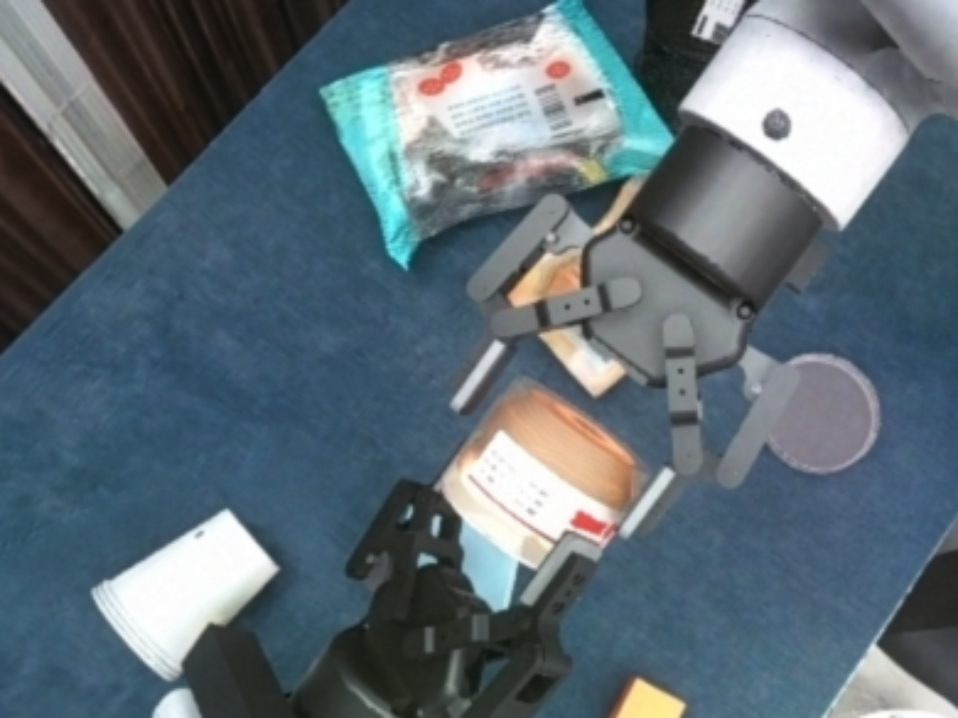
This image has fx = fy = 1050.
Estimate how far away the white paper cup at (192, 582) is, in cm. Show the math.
Actual span ~ 5.9 cm
Edges: (161, 550), (229, 619)
Span in the image = sqrt((229 - 161)**2 + (619 - 550)**2) = 97 px
Depth = focal length * actual span / span in the image = 1050 * 5.9 / 97 = 63.9 cm
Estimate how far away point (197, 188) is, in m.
0.752
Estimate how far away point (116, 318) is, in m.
0.726
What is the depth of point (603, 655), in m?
0.699
